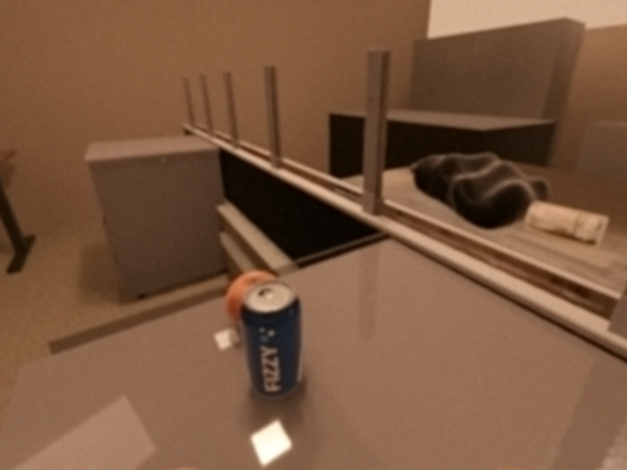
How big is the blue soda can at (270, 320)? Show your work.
True size ≈ 12.7 cm
Edge pixels: (267, 279), (277, 397)
Size in the image = √((277 − 267)² + (397 − 279)²) = 118 px
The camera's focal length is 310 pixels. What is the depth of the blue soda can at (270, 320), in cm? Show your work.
Depth = focal length × true size / size in the image = 310 × 12.7 / 118 = 33.4 cm
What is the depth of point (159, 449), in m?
0.297
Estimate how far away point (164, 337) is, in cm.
43.0
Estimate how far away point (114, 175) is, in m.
1.573
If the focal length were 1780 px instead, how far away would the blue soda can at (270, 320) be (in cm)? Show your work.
Depth = focal length × true size / size in the image = 1780 × 12.7 / 118 = 191.6 cm
